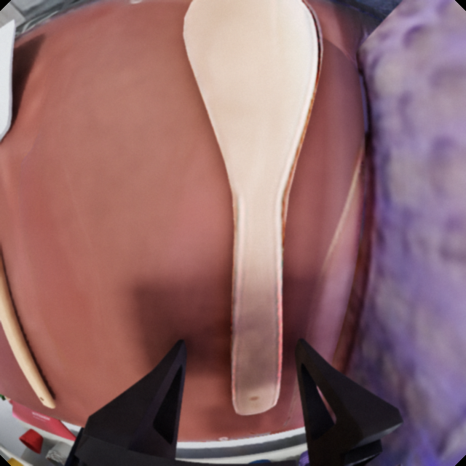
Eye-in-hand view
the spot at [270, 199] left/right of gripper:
right
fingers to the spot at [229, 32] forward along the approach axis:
3.8 cm
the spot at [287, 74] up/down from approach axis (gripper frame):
15.0 cm up
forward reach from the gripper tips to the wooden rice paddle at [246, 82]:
3.1 cm
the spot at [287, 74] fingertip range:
15.6 cm
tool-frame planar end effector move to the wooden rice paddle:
0.2 cm to the right, 14.2 cm up
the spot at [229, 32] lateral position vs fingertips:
0.7 cm to the left
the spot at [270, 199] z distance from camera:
10.5 cm
